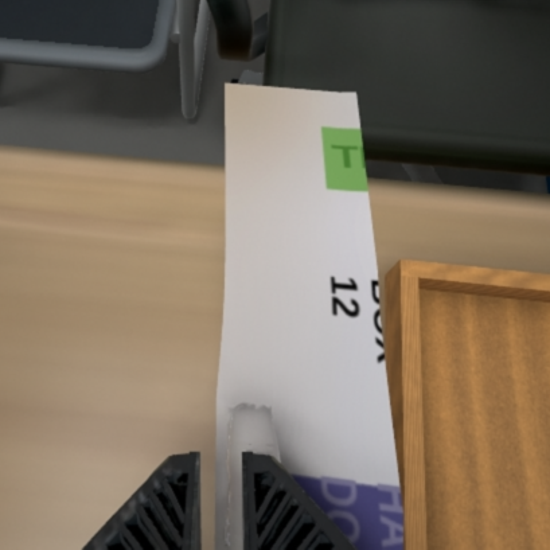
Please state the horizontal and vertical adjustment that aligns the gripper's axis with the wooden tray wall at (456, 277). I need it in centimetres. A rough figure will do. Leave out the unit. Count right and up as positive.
[10, -4]
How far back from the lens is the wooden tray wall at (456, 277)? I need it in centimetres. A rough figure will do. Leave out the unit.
24
